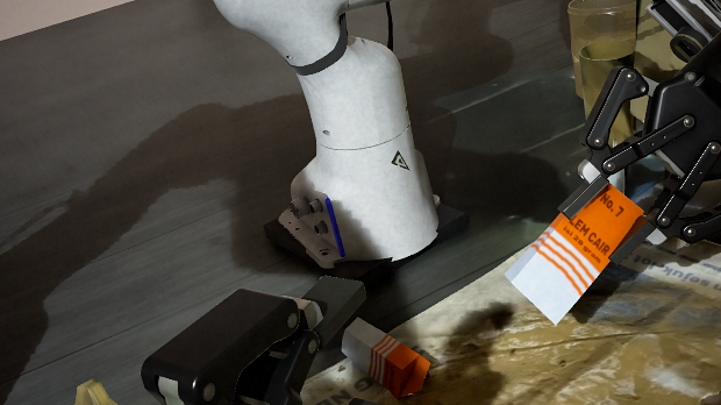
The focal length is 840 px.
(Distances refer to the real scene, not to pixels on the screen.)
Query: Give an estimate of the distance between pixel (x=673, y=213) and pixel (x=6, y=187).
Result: 1191 mm
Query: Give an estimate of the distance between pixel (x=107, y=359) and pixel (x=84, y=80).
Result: 1139 mm
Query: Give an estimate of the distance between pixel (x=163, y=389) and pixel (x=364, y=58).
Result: 643 mm
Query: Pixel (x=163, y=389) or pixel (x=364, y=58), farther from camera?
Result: pixel (x=364, y=58)
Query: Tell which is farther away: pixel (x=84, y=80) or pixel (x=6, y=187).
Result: pixel (x=84, y=80)
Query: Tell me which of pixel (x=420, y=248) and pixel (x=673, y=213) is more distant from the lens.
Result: pixel (x=420, y=248)
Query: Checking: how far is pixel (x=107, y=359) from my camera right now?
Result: 933 mm
